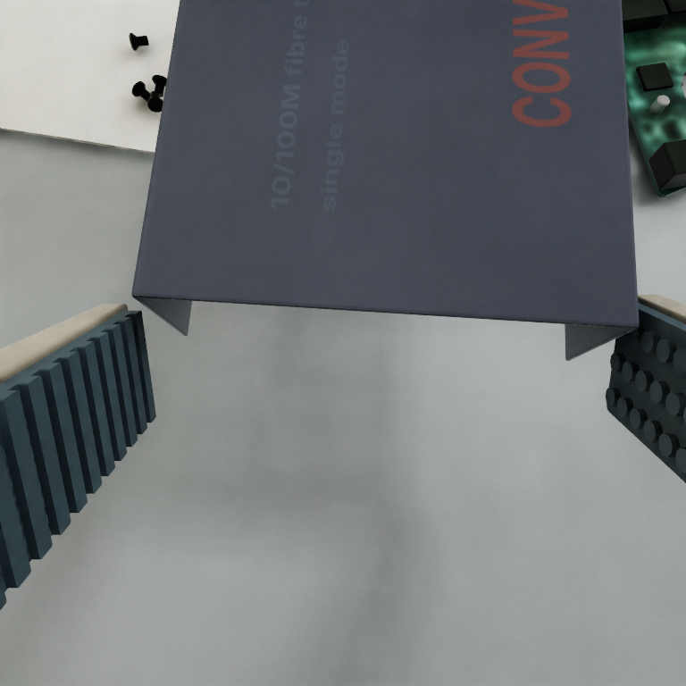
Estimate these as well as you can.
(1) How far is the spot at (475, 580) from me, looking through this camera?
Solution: Approximately 141 mm.
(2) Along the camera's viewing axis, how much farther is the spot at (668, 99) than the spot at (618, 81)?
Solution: by 85 mm
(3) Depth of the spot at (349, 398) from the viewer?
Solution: Close to 154 mm.
